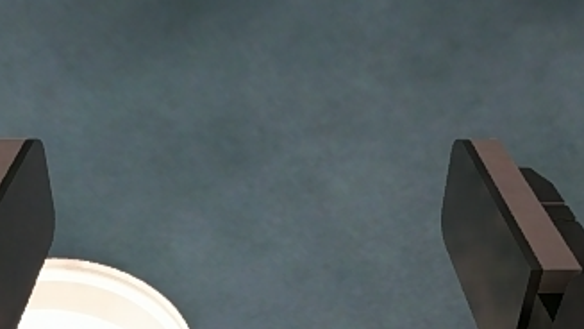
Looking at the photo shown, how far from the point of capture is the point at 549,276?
0.094m

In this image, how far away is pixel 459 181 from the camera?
0.402ft

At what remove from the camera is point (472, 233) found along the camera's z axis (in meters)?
0.116

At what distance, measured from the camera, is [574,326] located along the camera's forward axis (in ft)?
0.273

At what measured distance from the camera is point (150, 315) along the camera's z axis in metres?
0.214

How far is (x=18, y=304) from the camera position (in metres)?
0.110
